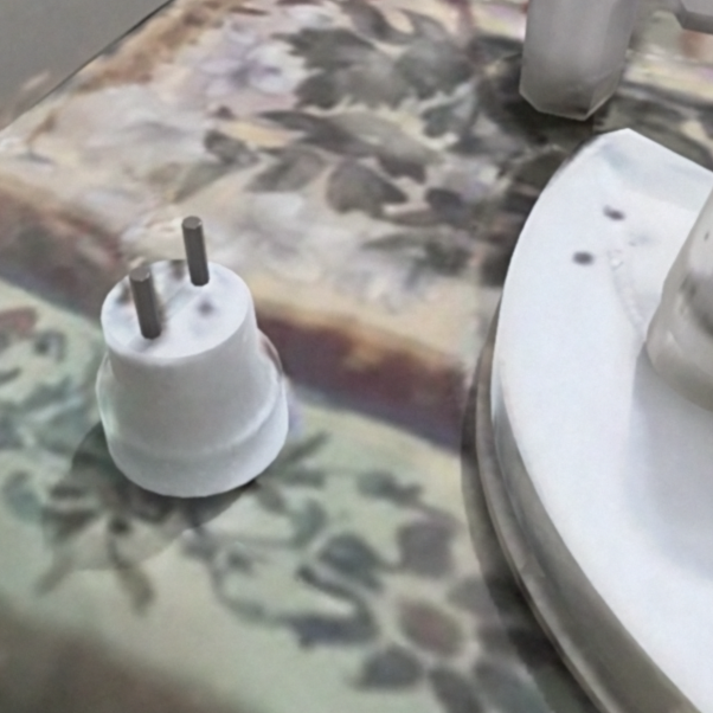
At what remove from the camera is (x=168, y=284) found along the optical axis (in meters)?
0.226

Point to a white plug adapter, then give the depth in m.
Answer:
(168, 409), 0.221 m

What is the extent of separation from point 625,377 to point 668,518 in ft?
0.118

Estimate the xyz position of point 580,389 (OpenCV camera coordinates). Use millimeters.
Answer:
(48, 7, 227)

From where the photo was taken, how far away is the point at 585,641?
206 mm

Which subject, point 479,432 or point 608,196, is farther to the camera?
point 608,196

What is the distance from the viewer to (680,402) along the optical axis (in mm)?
225

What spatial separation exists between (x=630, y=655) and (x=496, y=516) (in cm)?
4.3

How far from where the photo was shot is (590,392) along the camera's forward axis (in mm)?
227

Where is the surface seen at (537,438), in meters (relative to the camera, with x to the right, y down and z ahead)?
(0.037, 0.017, 0.218)

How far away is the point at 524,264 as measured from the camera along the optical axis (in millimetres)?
254

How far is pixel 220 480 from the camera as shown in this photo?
233 millimetres

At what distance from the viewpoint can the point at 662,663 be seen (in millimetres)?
184

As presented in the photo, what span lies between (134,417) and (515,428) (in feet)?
0.264

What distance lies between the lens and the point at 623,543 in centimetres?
20.1

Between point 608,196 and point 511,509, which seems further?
point 608,196

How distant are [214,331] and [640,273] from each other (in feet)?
0.339
